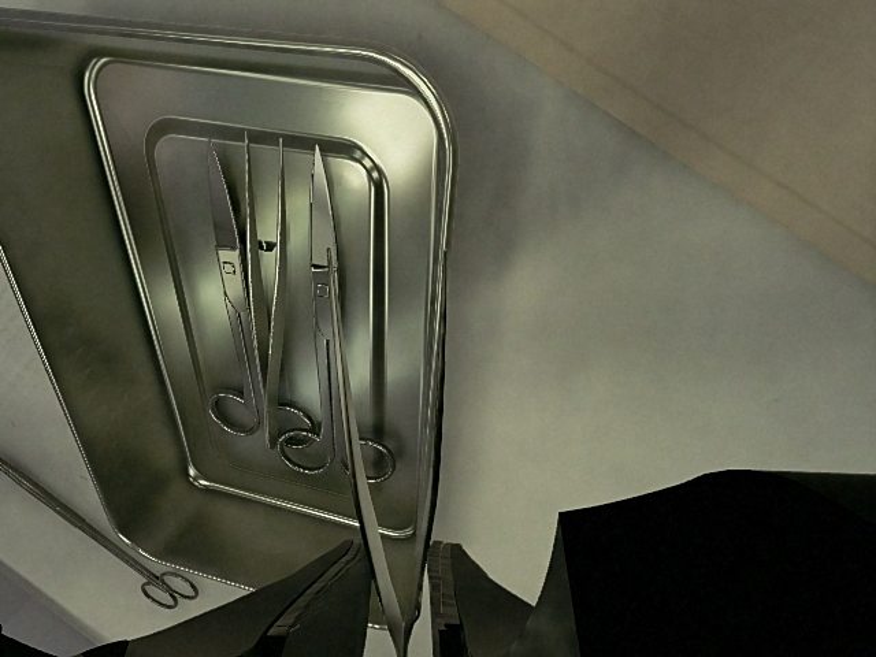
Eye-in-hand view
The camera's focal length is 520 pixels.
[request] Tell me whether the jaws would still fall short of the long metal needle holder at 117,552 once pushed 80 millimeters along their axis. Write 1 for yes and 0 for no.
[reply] 1
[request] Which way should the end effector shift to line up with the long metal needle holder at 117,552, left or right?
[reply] left
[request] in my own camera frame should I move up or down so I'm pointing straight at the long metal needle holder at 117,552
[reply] down
